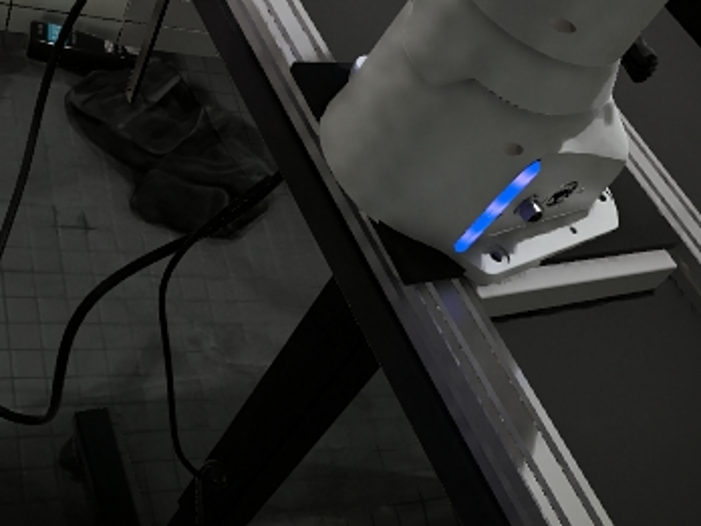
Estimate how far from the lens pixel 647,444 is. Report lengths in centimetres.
58.0
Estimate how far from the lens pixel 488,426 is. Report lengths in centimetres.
50.4
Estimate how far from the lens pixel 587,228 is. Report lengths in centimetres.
63.1
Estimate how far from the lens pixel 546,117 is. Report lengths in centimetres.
51.0
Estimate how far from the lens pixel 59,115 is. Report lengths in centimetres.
180.1
